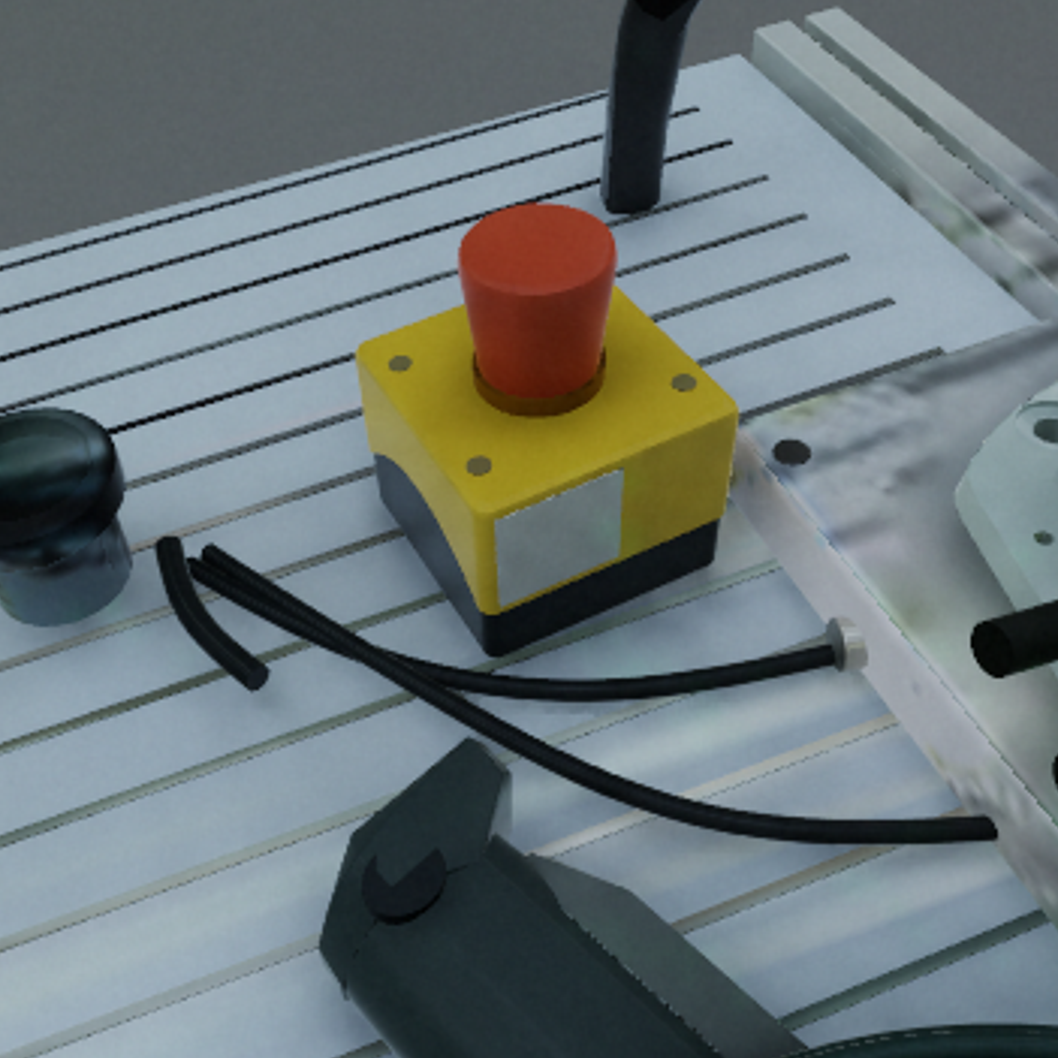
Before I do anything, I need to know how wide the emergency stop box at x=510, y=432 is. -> It measures about 9.1cm.
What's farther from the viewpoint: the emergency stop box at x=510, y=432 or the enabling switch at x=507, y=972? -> The emergency stop box is deeper.
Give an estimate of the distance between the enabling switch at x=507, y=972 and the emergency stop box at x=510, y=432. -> Straight line: 13.2cm.
